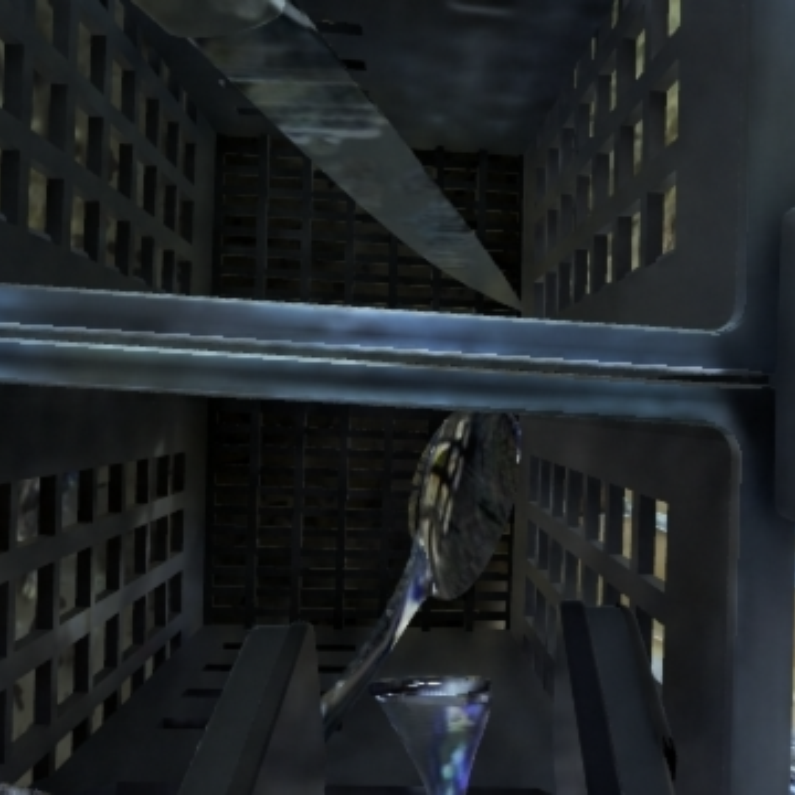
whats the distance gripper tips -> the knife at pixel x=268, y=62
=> 8.9 centimeters
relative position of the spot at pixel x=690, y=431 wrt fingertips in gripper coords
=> 2.9 centimeters to the right; 2.6 centimeters up; 1.2 centimeters forward
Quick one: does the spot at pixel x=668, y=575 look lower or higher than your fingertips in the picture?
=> higher
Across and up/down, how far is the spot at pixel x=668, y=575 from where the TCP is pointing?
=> 2.8 centimeters to the right; 0.7 centimeters up
